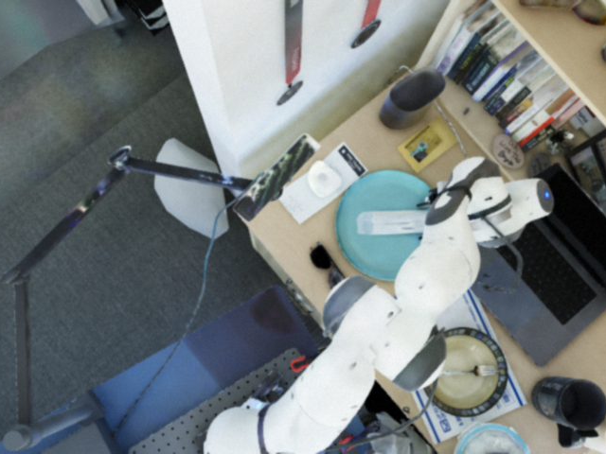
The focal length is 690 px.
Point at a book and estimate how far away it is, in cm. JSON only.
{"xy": [575, 96], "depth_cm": 147.0}
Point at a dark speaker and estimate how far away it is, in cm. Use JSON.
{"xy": [412, 94], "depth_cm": 154.3}
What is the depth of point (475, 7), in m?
1.442
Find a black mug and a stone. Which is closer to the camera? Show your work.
Black mug: pixel (549, 392), depth: about 149.4 cm
Stone: pixel (514, 154), depth: about 166.0 cm
Compare the depths: 149.4 < 166.0
Answer: black mug
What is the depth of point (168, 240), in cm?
240.3
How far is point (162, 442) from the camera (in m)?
1.585
